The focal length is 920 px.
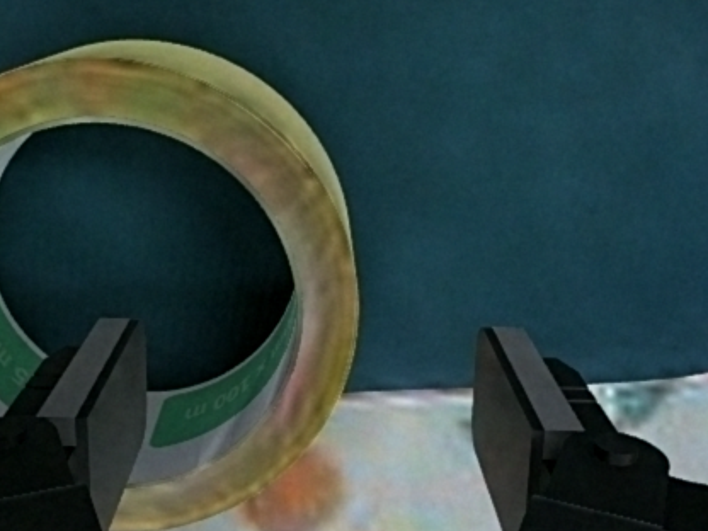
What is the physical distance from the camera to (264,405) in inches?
7.54

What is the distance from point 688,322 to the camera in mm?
234

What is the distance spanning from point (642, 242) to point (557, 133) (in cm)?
3.5

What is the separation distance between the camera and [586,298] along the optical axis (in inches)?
9.09

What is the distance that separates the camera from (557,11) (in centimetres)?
20.8

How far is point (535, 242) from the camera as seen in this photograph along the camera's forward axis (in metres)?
0.226

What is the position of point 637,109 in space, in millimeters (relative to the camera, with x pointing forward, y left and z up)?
(216, -66, 37)

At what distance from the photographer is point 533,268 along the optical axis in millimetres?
228

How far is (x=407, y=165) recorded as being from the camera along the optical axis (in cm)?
21.8

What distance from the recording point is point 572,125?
21.7cm

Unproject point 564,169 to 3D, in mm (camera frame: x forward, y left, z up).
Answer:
(220, -49, 23)

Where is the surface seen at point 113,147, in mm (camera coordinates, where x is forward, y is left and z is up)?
(214, 58, 28)

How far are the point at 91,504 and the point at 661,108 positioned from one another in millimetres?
171

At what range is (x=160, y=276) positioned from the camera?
0.224 m
